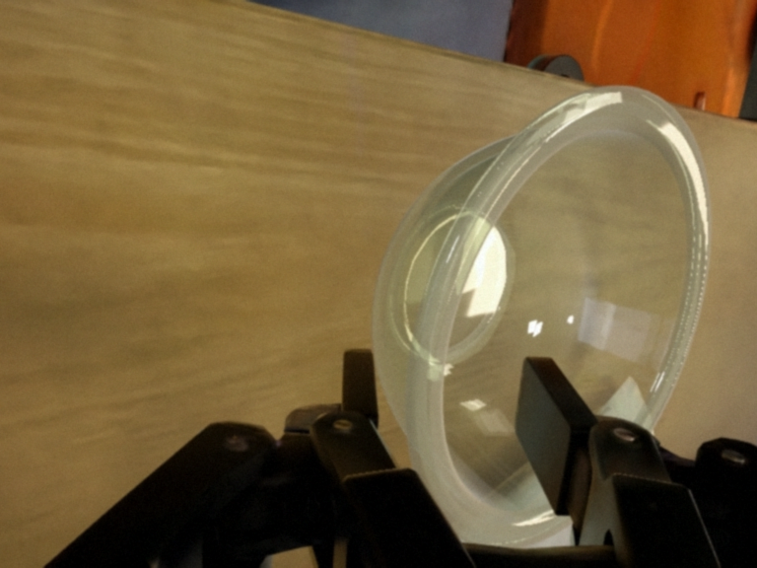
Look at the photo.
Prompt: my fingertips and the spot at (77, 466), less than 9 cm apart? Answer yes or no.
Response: No.

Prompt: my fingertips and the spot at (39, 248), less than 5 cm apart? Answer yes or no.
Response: No.

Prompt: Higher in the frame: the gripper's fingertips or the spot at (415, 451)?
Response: The gripper's fingertips.

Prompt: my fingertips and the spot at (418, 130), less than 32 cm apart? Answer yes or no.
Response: Yes.

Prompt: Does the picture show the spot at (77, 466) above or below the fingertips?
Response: Below.

